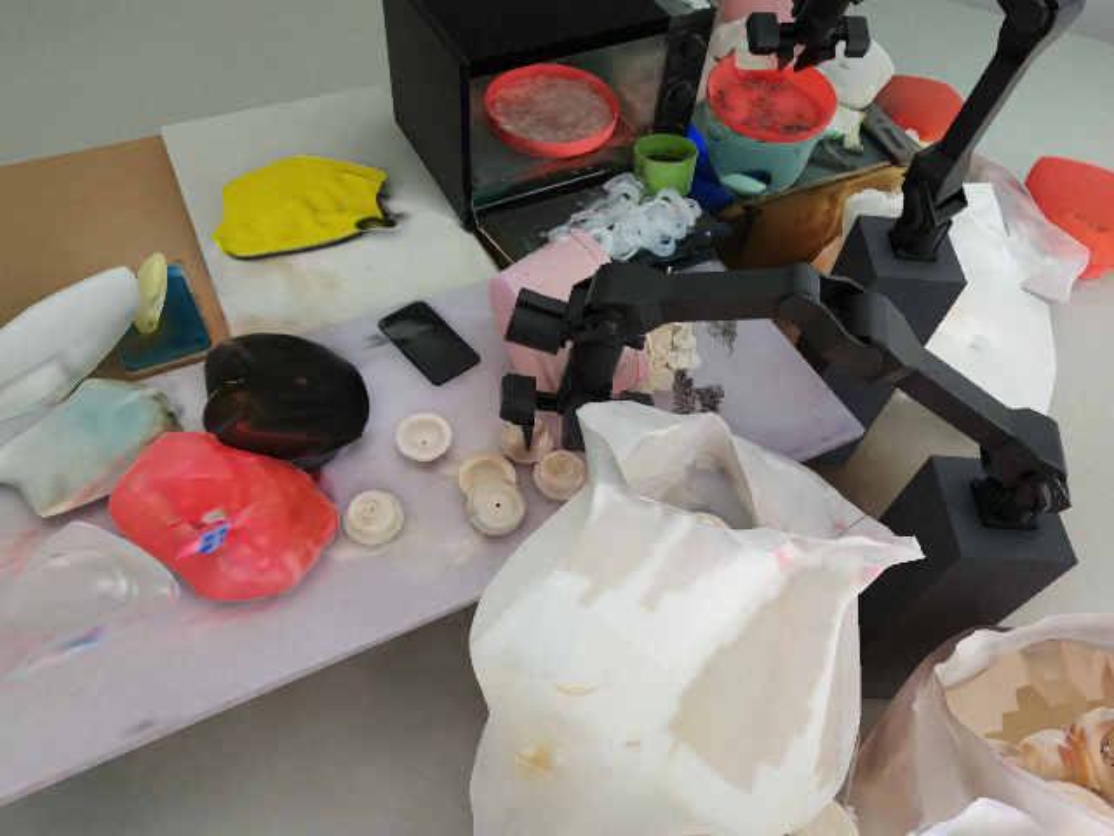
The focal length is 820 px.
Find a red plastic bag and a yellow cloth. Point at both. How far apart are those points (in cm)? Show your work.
Red plastic bag: at (246, 523), depth ~ 92.6 cm
Yellow cloth: at (310, 206), depth ~ 133.1 cm
Offset in the image plane ~ 46.5 cm
Depth offset = 133.1 - 92.6 = 40.5 cm
Distance = sqrt(offset in the image plane**2 + depth offset**2) = sqrt(46.5**2 + 40.5**2) = 61.7 cm
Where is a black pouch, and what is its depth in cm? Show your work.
Pixel: (303, 394)
Edge pixels: (207, 394), (368, 400)
Apparent span = sqrt((368 - 207)**2 + (400 - 394)**2) = 161 px
Physical span ~ 21.3 cm
Distance from the camera = focal length * physical span / apparent span = 820 * 21.3 / 161 = 108.5 cm
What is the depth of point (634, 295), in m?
0.818
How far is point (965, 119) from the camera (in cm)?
108.1
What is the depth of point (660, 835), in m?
0.830
